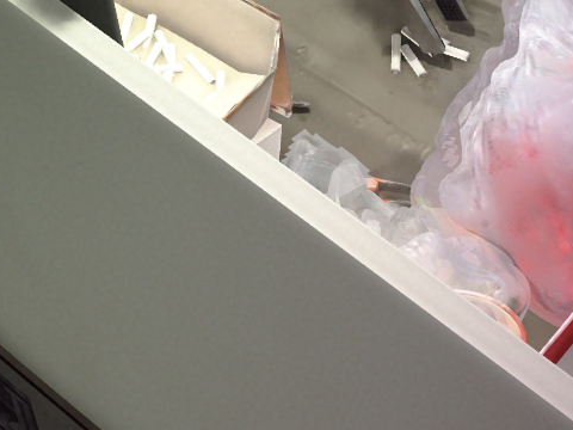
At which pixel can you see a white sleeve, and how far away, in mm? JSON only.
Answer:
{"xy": [394, 47], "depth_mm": 2161}

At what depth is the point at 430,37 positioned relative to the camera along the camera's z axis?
83.37 inches

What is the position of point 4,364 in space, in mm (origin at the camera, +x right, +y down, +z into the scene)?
(-223, 118, 2031)

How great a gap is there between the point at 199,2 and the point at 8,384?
721 mm

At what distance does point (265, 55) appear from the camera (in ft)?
6.427

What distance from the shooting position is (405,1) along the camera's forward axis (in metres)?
2.095

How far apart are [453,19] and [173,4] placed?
0.899 feet

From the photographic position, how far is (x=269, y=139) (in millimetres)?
1988

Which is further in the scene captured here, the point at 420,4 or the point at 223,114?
the point at 420,4

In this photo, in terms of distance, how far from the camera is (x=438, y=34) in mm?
2121

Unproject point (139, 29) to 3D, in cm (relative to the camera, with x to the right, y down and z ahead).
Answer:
(-11.5, -14.5, 201.4)

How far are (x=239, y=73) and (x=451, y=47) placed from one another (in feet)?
0.810

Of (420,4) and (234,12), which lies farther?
(420,4)

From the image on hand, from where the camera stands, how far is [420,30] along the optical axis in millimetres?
2116

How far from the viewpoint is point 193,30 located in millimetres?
1999

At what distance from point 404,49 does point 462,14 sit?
0.058m

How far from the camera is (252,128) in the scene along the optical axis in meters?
1.964

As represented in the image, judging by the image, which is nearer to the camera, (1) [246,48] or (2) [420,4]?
(1) [246,48]
